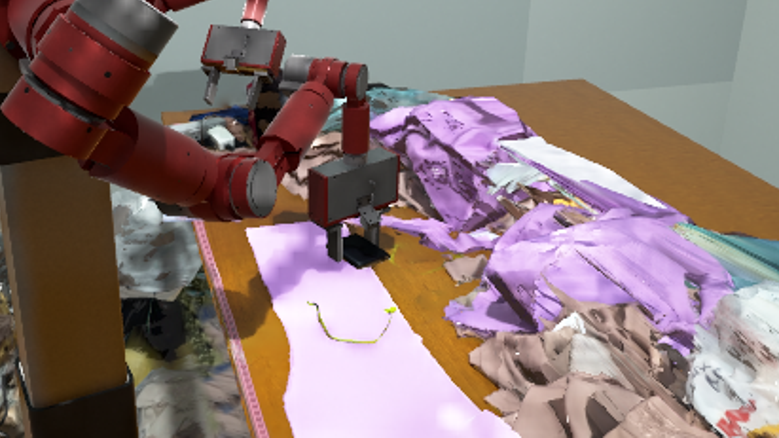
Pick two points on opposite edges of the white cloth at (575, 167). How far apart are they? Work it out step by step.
True size: about 29.1 cm
Edge pixels: (515, 140), (666, 207)
Size in the image = sqrt((666 - 515)^2 + (207 - 140)^2) = 165 px
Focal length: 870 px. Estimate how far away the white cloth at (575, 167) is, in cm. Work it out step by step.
Distance = focal length * true size / size in the image = 870 * 29.1 / 165 = 153.4 cm
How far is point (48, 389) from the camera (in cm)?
134.8
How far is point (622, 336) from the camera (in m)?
1.10
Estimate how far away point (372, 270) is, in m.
1.40
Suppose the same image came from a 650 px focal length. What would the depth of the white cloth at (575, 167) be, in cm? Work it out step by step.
Distance = focal length * true size / size in the image = 650 * 29.1 / 165 = 114.6 cm
